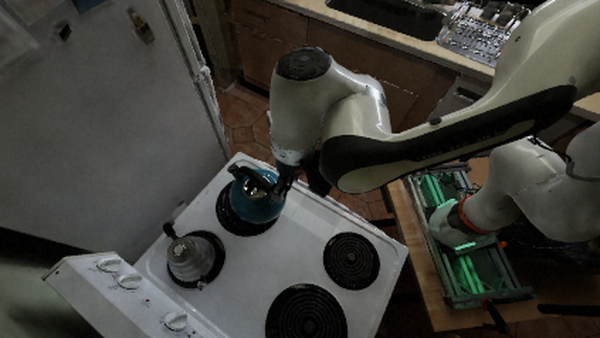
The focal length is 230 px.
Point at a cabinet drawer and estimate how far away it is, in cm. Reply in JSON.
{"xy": [258, 13], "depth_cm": 164.3}
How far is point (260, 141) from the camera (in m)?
2.094
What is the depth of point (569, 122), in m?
1.150
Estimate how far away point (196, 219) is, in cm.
82.7
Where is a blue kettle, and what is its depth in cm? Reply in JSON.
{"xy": [239, 199], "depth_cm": 74.7}
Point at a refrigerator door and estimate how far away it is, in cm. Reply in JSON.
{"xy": [204, 70], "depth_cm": 89.9}
